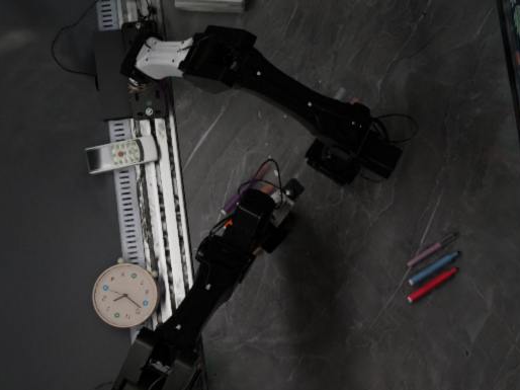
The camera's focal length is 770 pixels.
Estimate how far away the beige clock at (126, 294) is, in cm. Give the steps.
True span ~ 12.7 cm
Edge pixels: (95, 282), (157, 307)
Span in the image = sqrt((157 - 95)**2 + (307 - 282)**2) = 67 px
Distance from the camera = focal length * true span / span in the image = 770 * 12.7 / 67 = 146.0 cm
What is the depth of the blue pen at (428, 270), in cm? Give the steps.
True span ~ 12.5 cm
Edge pixels: (409, 283), (460, 251)
Span in the image = sqrt((460 - 409)**2 + (283 - 251)**2) = 60 px
Distance from the camera = focal length * true span / span in the image = 770 * 12.5 / 60 = 160.4 cm
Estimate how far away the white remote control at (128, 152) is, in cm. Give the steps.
True span ~ 13.8 cm
Edge pixels: (87, 162), (156, 147)
Span in the image = sqrt((156 - 87)**2 + (162 - 147)**2) = 71 px
Distance from the camera = focal length * true span / span in the image = 770 * 13.8 / 71 = 149.7 cm
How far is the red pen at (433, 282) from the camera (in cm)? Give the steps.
True span ~ 12.2 cm
Edge pixels: (408, 300), (457, 267)
Span in the image = sqrt((457 - 408)**2 + (300 - 267)**2) = 59 px
Distance from the camera = focal length * true span / span in the image = 770 * 12.2 / 59 = 159.2 cm
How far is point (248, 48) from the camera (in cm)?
118.4
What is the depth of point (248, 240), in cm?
130.0
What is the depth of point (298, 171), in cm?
159.3
